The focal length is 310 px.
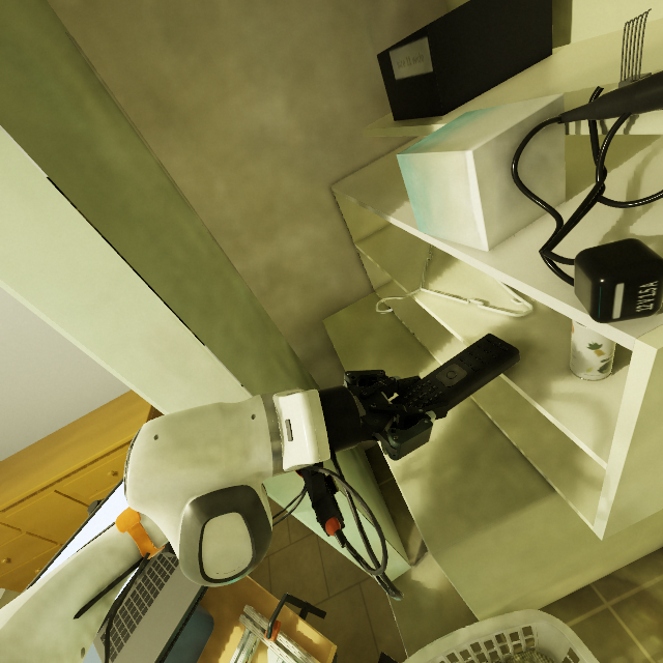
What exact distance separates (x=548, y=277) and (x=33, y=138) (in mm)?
546

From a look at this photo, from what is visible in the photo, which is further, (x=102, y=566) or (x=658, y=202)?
(x=102, y=566)

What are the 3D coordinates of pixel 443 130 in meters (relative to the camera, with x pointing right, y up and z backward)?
(0.138, 0.248, -0.381)

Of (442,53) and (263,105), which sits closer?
(442,53)

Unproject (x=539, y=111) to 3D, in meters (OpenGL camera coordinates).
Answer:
(0.197, 0.209, -0.294)

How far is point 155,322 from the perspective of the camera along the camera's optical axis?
16.74 inches

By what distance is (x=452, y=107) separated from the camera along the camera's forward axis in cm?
53.1

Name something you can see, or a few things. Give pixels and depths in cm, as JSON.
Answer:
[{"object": "black box", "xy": [473, 34], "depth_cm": 48.6}, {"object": "black remote", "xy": [441, 381], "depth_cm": 41.6}, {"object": "white laundry basket", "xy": [547, 628], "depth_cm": 77.1}]

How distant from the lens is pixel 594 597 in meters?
0.914

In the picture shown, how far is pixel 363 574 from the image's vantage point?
1.526m

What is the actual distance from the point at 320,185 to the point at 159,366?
66.5cm

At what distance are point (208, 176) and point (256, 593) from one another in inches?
47.89

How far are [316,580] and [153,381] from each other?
5.446ft

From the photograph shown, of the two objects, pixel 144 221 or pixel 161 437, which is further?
pixel 144 221

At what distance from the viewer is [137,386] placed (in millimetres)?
458

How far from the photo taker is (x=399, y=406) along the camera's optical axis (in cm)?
37.0

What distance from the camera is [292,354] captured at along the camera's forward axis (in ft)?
3.560

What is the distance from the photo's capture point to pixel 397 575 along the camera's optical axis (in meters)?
1.134
